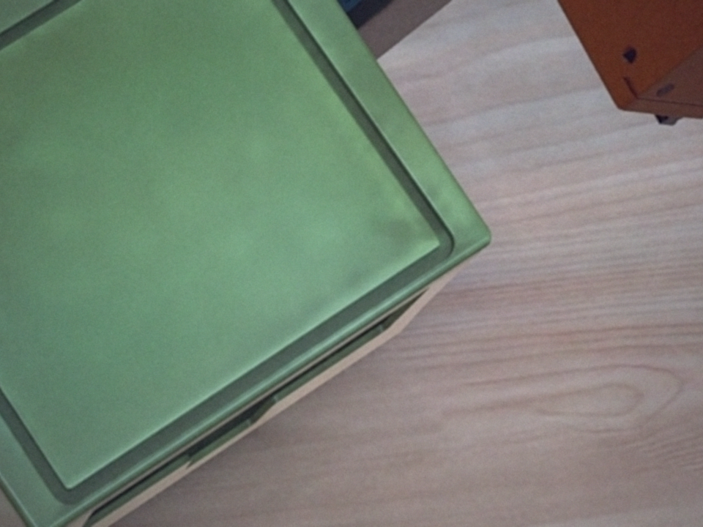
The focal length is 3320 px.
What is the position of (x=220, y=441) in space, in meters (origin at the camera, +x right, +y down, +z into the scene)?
(-0.036, 0.049, 0.912)

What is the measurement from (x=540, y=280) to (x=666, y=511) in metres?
0.080

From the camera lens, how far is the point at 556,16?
1027mm

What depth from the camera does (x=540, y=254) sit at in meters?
0.998

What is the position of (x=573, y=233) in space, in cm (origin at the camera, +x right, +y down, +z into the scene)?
(6.7, -0.9, 100.1)

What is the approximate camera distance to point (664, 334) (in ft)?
3.251

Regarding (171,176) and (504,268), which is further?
(504,268)

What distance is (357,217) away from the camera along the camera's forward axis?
2.713ft

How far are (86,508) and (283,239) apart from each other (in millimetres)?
83

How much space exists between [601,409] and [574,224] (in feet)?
0.194

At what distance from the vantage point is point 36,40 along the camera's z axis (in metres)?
0.821

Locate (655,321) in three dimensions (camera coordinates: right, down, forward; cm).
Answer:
(9.1, 1.7, 99.2)

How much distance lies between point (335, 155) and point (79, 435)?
0.096 meters

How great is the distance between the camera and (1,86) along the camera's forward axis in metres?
0.817

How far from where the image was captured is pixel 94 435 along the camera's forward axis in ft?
2.639

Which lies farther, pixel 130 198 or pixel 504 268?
pixel 504 268

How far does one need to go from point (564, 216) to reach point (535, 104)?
38 mm

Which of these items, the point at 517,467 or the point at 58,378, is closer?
the point at 58,378

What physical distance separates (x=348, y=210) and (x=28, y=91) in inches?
3.33

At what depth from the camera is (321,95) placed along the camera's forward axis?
2.728 ft

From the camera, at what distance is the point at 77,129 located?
81.9 cm
